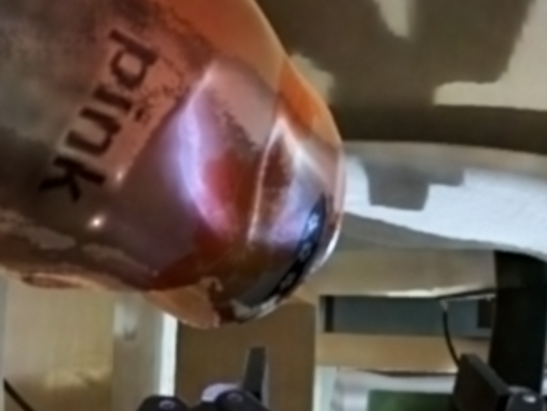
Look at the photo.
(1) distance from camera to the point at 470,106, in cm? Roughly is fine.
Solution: Somewhere near 11 cm.
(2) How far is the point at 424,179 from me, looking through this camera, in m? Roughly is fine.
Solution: Looks like 0.12 m.
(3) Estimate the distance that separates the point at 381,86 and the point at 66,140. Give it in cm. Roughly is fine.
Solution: ~10 cm
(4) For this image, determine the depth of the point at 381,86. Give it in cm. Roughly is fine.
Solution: Estimated at 11 cm.
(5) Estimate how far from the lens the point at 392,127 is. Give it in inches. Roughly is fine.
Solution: Somewhere near 5 in.
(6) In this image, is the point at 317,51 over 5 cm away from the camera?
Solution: Yes.
